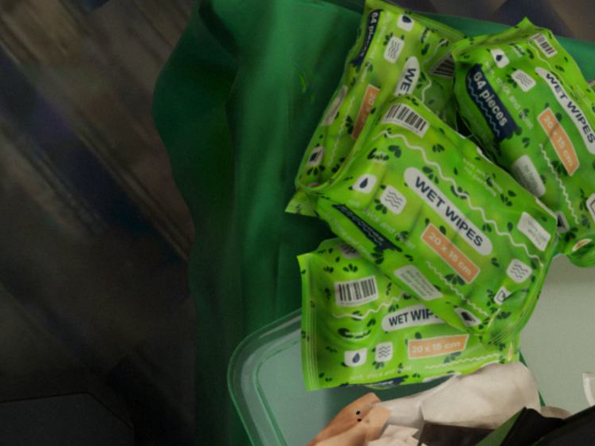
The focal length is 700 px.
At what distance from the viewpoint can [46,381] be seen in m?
1.093

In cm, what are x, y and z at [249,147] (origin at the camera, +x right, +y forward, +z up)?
(-4.1, 60.5, 6.5)

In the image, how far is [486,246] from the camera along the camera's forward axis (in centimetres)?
49.0

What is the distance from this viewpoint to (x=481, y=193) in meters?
0.493

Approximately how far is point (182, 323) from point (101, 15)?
0.579 m

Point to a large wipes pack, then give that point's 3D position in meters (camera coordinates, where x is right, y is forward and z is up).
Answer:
[501, 98], at (0.156, 0.528, 0.095)

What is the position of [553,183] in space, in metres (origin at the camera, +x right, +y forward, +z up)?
(0.200, 0.540, 0.031)

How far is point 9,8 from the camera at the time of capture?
1217 mm

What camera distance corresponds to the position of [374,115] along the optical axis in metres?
0.501

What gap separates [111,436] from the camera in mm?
1014

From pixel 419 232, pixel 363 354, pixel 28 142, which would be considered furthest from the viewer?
pixel 28 142

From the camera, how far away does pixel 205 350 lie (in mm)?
841

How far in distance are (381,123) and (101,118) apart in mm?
882

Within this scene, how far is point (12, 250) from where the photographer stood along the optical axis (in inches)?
47.64

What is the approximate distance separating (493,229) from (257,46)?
0.828 feet

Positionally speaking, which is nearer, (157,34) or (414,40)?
(414,40)

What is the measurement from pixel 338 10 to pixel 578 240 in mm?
278

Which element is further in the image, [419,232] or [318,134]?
[318,134]
